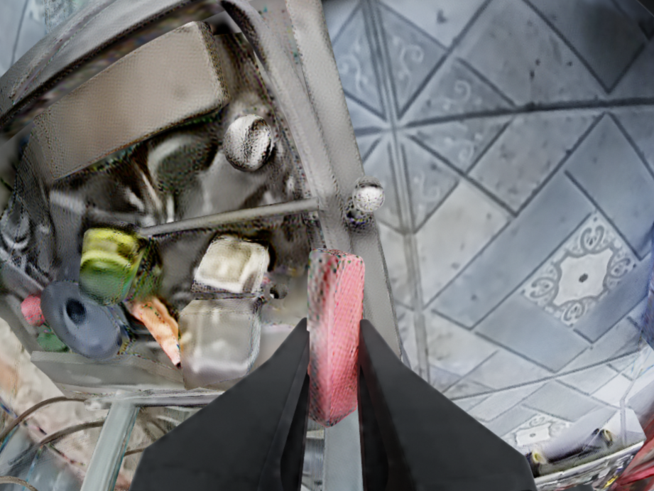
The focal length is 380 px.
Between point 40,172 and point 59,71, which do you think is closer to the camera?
point 59,71

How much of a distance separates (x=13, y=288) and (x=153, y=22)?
26.7cm

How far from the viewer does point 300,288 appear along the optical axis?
0.240 m

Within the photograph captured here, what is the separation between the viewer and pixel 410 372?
78mm

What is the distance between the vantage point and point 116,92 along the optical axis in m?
0.143

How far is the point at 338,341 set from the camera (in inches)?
4.09

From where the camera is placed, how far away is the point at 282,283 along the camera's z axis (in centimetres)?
24.3

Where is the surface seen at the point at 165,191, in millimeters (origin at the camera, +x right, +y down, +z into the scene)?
(-94, -31, 203)

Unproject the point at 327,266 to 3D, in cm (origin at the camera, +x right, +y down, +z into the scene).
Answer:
(0.0, 0.5, 9.4)

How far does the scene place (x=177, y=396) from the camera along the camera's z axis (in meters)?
0.299

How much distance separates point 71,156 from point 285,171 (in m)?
0.116

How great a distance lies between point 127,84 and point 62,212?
3.99 inches

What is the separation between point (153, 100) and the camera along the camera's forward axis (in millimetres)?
145

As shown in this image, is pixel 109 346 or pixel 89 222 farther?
pixel 109 346

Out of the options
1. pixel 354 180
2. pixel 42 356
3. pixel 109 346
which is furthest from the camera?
pixel 42 356

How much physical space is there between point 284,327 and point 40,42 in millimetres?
234

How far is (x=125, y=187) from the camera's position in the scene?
0.210 metres

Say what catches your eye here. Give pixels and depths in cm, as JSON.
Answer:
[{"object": "translucent plastic box", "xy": [232, 338], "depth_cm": 21.5}, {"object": "dark grey disc", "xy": [65, 314], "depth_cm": 22.0}, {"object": "brown block", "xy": [156, 104], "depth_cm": 14.6}, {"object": "green yellow cylinder", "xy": [111, 239], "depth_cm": 18.9}, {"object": "rod", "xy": [245, 216], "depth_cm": 17.1}]
